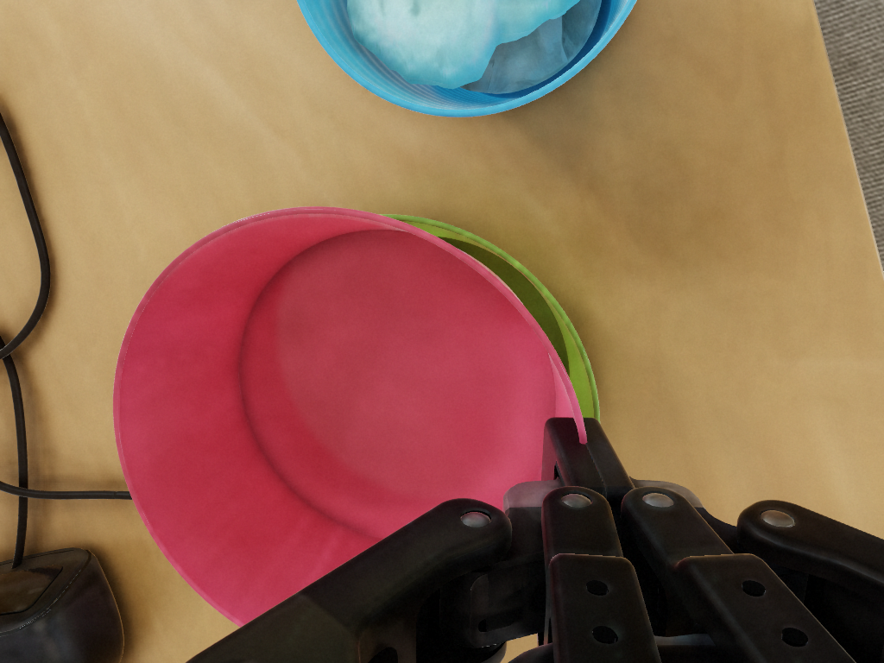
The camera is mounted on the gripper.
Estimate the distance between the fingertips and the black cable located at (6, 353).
The straight-line distance between the gripper tips and the black cable located at (6, 353) is 234 mm.
